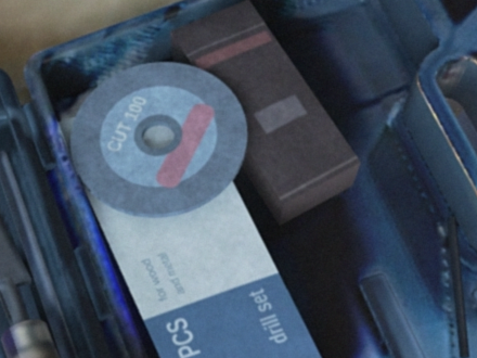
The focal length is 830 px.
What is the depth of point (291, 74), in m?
0.421
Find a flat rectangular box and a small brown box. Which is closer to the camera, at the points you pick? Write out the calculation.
Flat rectangular box: pixel (209, 327), depth ≈ 37.1 cm
Small brown box: pixel (291, 116), depth ≈ 41.3 cm
Comparison: 37.1 < 41.3
Closer to the camera: flat rectangular box
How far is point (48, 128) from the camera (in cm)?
41.0
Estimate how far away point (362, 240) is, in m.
0.418
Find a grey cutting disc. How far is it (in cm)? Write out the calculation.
Pixel: (111, 167)
Opposite edges: (70, 139), (246, 139)
Size in the image = 246 - 70 = 176 px
True size ≈ 8.7 cm
Distance from the camera = focal length × true size / size in the image = 830 × 8.7 / 176 = 41.0 cm
